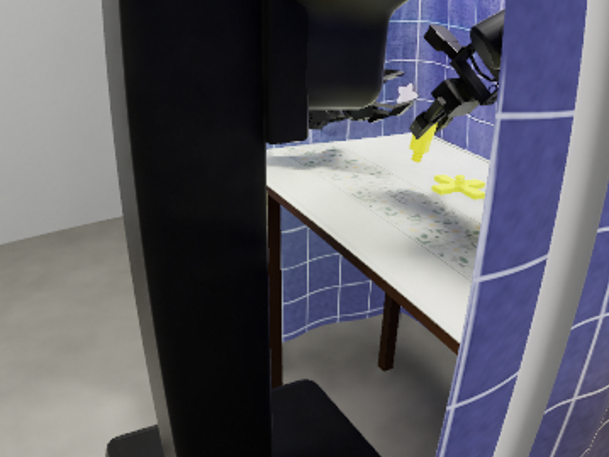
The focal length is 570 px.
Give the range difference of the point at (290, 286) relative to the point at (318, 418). 1.2 feet
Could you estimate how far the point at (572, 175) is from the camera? 0.8 feet
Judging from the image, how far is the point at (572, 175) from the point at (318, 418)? 3.7 feet
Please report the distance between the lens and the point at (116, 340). 6.3 feet
